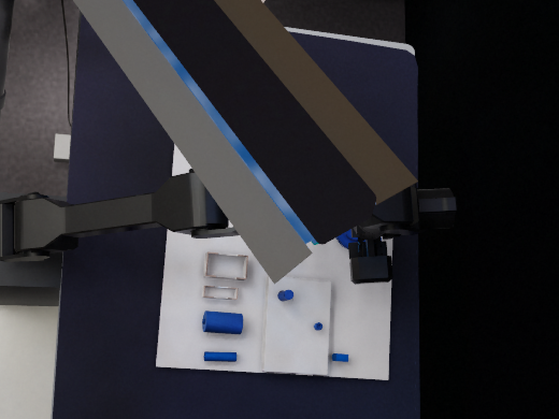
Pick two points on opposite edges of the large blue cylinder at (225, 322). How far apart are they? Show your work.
Physical span ≈ 6.2 cm
Edge pixels: (202, 321), (242, 324)
Span in pixels = √((242 - 202)² + (324 - 321)²) = 40 px
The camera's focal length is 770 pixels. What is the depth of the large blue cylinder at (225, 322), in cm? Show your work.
Distance = focal length × physical span / span in pixels = 770 × 6.2 / 40 = 119.3 cm
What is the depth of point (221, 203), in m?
0.59
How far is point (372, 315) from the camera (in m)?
1.29
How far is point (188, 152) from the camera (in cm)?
60.9
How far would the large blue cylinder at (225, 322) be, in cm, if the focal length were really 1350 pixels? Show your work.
Distance = focal length × physical span / span in pixels = 1350 × 6.2 / 40 = 209.2 cm
